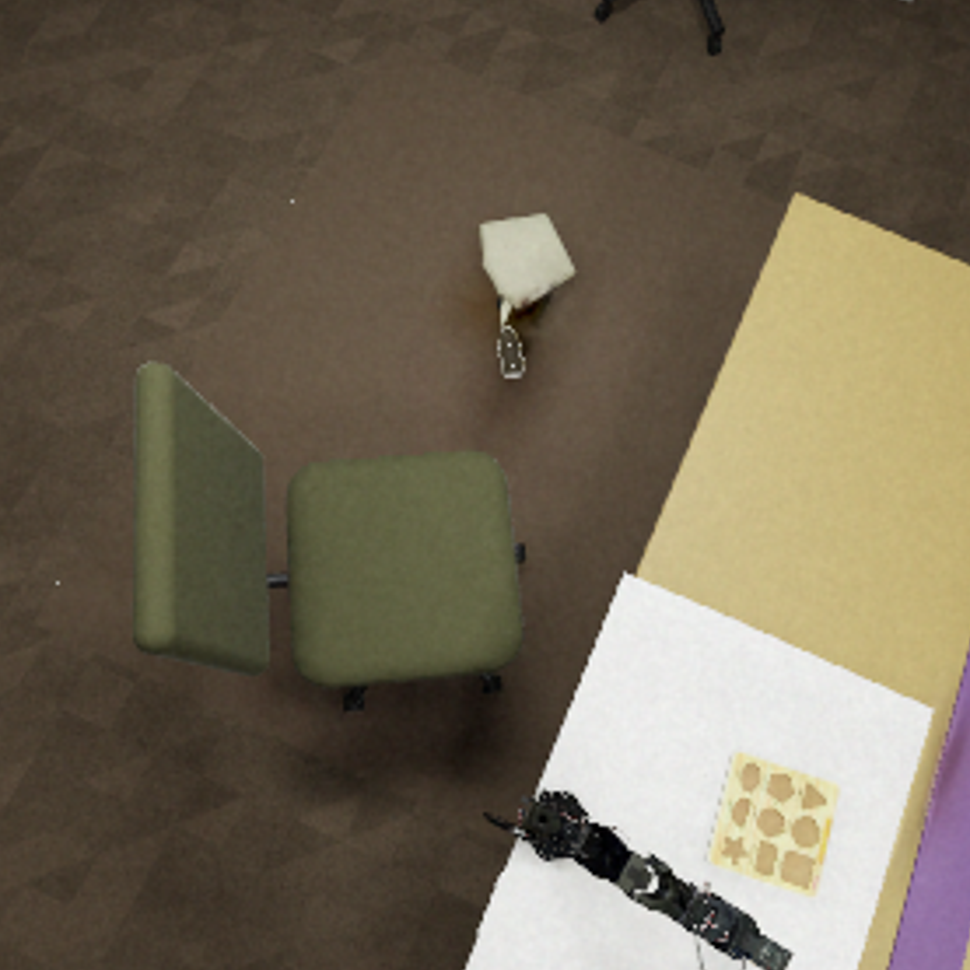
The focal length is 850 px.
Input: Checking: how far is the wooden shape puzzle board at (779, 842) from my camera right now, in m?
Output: Somewhere near 1.36 m.
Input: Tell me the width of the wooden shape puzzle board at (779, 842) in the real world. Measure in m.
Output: The wooden shape puzzle board at (779, 842): about 0.18 m.
